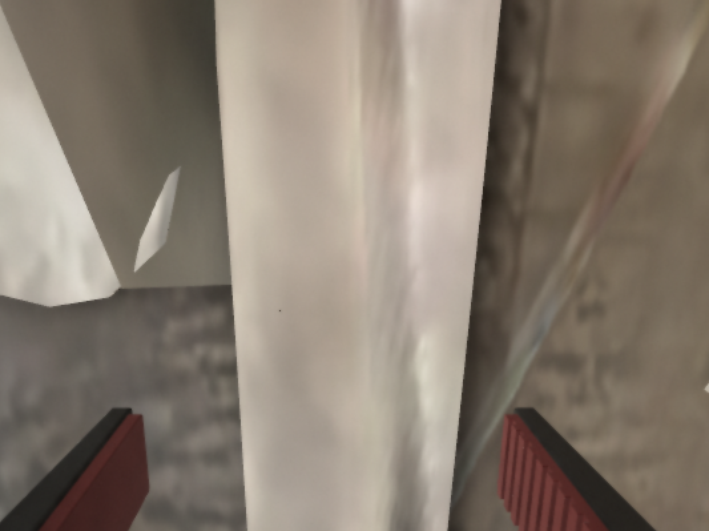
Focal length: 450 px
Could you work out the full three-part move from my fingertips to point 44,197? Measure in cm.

Left 7.6 centimetres, up 5.9 centimetres, forward 1.5 centimetres

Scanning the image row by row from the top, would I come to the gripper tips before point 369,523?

Yes

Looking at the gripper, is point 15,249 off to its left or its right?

Left

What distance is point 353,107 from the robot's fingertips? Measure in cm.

~8.3 centimetres

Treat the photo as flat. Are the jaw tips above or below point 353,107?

Below

